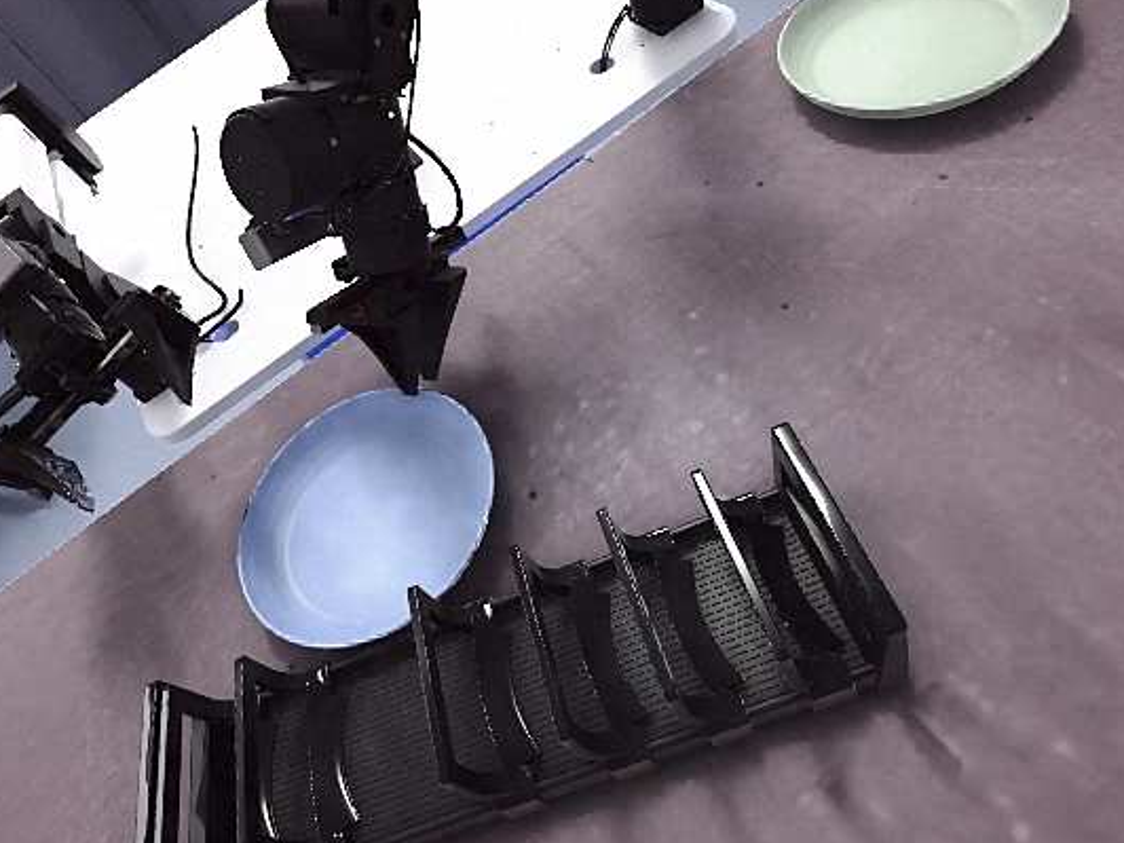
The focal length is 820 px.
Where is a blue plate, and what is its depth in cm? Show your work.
Pixel: (381, 491)
Edge pixels: (262, 622), (471, 414)
Apparent span = √((471 - 262)² + (622 - 414)²) = 295 px
Physical span ≈ 19.8 cm
Depth = focal length × physical span / apparent span = 820 × 19.8 / 295 = 55.0 cm
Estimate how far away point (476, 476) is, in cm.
56.7
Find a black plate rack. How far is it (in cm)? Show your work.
Pixel: (708, 658)
Edge pixels: (137, 800), (861, 545)
Apparent span = √((861 - 137)² + (800 - 545)²) = 768 px
Physical span ≈ 39.4 cm
Depth = focal length × physical span / apparent span = 820 × 39.4 / 768 = 42.1 cm
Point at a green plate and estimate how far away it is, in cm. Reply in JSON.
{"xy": [1000, 15], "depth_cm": 62.9}
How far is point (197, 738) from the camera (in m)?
0.50
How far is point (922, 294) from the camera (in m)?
0.52
